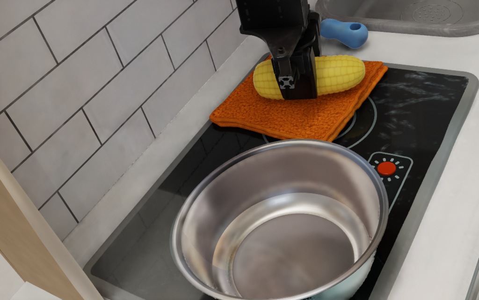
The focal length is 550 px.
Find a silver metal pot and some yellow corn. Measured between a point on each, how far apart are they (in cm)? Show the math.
Silver metal pot: pixel (270, 205), depth ≈ 36.9 cm
Yellow corn: pixel (339, 77), depth ≈ 41.4 cm
Difference across the image ≈ 10.6 cm
Depth difference = 41.4 - 36.9 = 4.5 cm
Distance = sqrt(difference across the image^2 + depth difference^2) = sqrt(10.6^2 + 4.5^2) = 11.5 cm
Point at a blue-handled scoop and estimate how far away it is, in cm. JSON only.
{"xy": [337, 29], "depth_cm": 49.4}
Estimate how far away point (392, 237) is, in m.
0.33
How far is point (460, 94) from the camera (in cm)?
41.3
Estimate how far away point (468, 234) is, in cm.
32.8
